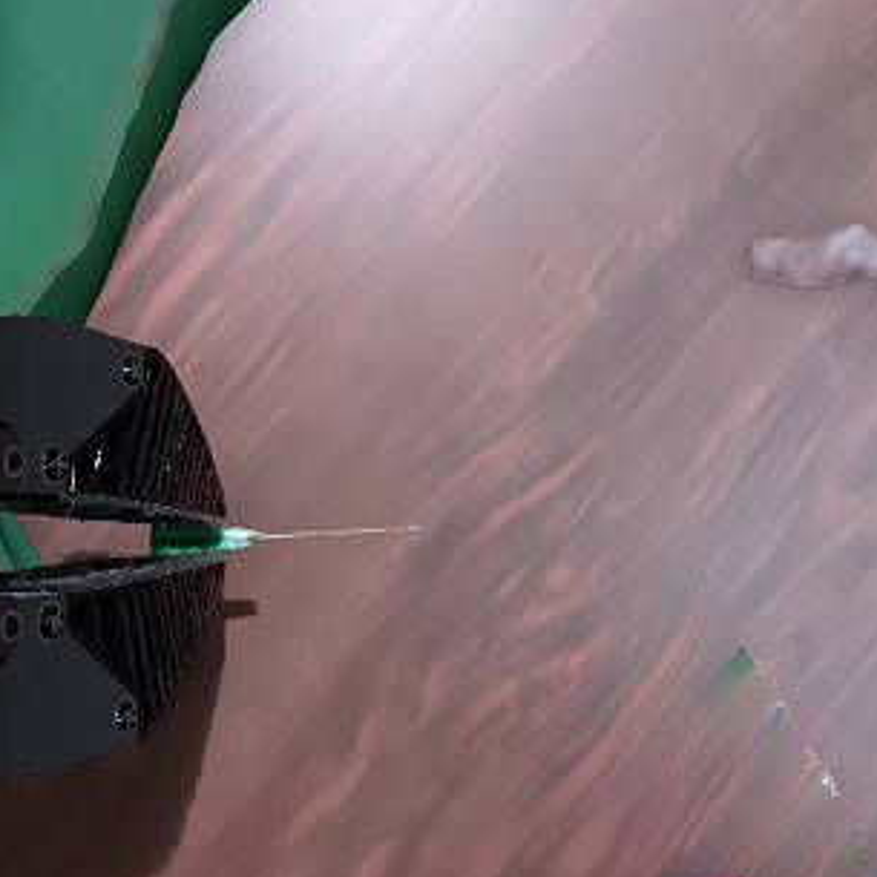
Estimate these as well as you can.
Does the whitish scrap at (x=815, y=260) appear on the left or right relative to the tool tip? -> right
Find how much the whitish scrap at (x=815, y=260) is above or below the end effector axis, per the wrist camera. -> up: 7.6 centimeters
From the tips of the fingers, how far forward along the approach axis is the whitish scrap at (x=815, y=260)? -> 7.5 centimeters
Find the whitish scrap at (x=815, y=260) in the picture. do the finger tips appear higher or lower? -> lower
